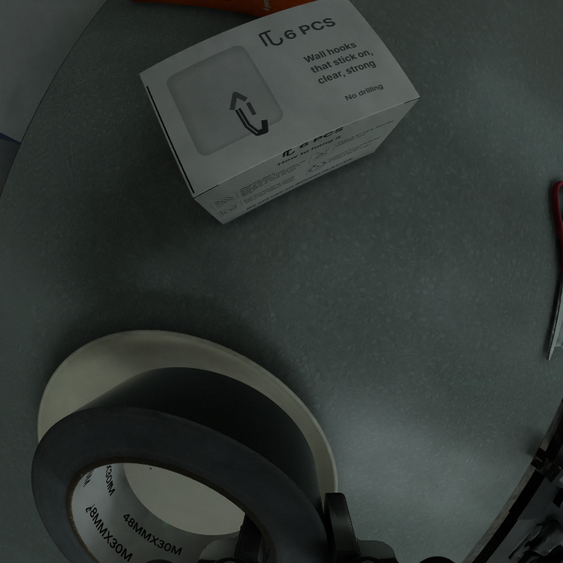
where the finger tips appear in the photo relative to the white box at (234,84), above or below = below
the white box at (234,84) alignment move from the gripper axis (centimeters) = 3.0 to the left; 19.4 up
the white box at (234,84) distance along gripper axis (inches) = 1.3
